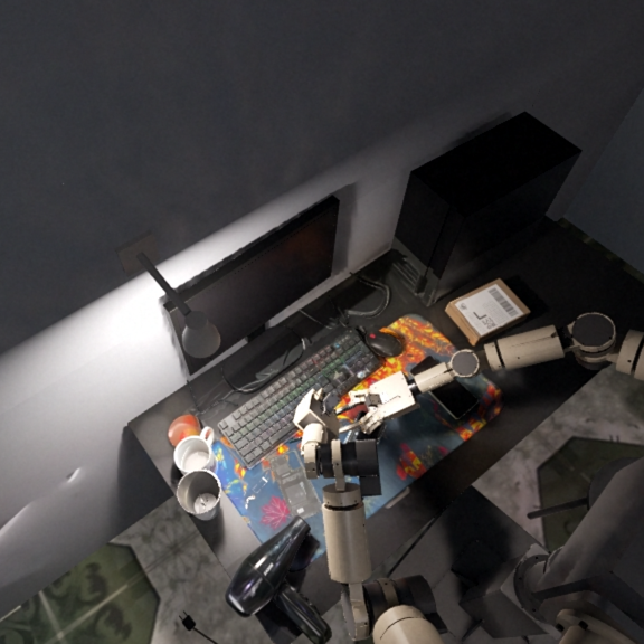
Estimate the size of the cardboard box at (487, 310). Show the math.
Actual size ~ 18.2 cm
Opposite edges: (457, 326), (517, 296)
Size in pixels = sqrt((517 - 457)**2 + (326 - 296)**2) = 67 px
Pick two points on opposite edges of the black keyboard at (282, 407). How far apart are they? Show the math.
Actual size ~ 43.1 cm
Opposite edges: (232, 446), (367, 344)
Size in pixels = sqrt((367 - 232)**2 + (446 - 344)**2) = 169 px
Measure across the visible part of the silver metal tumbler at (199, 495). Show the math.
Actual size ~ 10.1 cm
Opposite edges: (199, 469), (199, 518)
Size in pixels = 518 - 469 = 49 px
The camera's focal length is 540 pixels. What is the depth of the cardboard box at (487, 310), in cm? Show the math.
Distance = focal length * actual size / size in pixels = 540 * 18.2 / 67 = 146.7 cm
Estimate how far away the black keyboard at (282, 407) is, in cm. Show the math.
Distance = focal length * actual size / size in pixels = 540 * 43.1 / 169 = 137.7 cm
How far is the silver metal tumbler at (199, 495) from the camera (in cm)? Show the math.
Distance = focal length * actual size / size in pixels = 540 * 10.1 / 49 = 111.3 cm
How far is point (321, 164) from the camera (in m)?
1.137
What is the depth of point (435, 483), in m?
1.261
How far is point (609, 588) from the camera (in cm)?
69.4
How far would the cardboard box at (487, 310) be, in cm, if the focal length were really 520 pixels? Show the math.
Distance = focal length * actual size / size in pixels = 520 * 18.2 / 67 = 141.3 cm
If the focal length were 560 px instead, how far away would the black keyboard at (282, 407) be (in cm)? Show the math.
Distance = focal length * actual size / size in pixels = 560 * 43.1 / 169 = 142.8 cm
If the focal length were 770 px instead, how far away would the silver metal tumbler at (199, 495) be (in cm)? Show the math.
Distance = focal length * actual size / size in pixels = 770 * 10.1 / 49 = 158.7 cm
